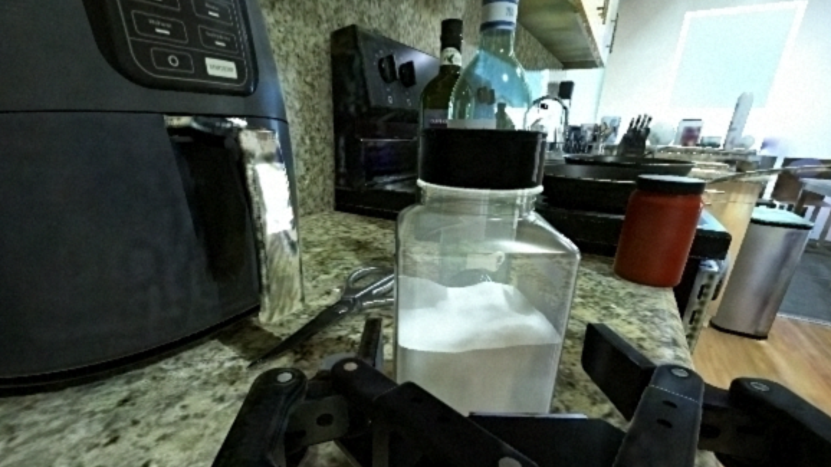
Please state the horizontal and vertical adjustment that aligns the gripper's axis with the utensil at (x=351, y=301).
The in-plane displacement from the gripper axis to the utensil at (x=351, y=301) amounts to 9 centimetres to the left and 6 centimetres down.
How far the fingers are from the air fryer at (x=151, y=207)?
The air fryer at (x=151, y=207) sits 21 centimetres from the gripper's fingertips.
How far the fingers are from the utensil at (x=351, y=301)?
The utensil at (x=351, y=301) sits 20 centimetres from the gripper's fingertips.
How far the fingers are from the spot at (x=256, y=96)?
The spot at (x=256, y=96) sits 23 centimetres from the gripper's fingertips.
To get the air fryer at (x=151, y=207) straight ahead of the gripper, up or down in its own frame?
For pointing at the air fryer at (x=151, y=207), the required vertical shift in the gripper's frame is up.
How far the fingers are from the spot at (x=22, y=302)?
The spot at (x=22, y=302) sits 25 centimetres from the gripper's fingertips.
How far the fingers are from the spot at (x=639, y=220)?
The spot at (x=639, y=220) sits 35 centimetres from the gripper's fingertips.
